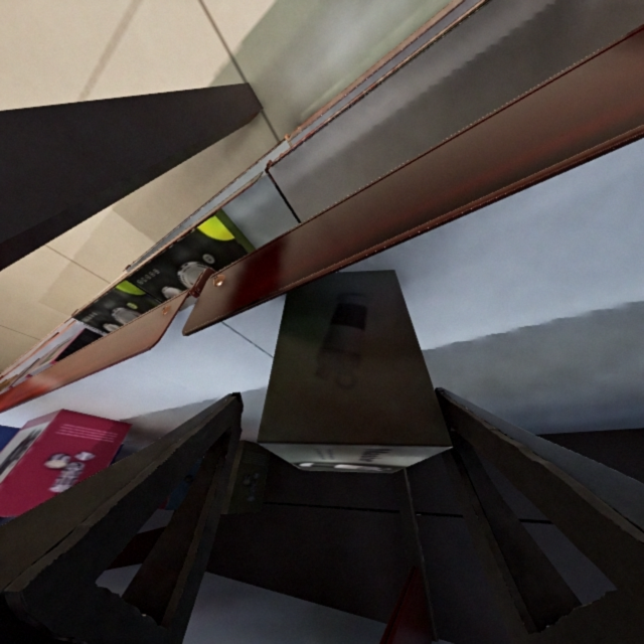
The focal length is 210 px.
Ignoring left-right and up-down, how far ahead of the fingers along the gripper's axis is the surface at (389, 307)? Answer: 0.040 m
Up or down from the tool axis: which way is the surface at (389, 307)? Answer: up
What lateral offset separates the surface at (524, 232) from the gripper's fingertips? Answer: 0.106 m right
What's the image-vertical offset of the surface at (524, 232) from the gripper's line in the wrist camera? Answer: 0.067 m up
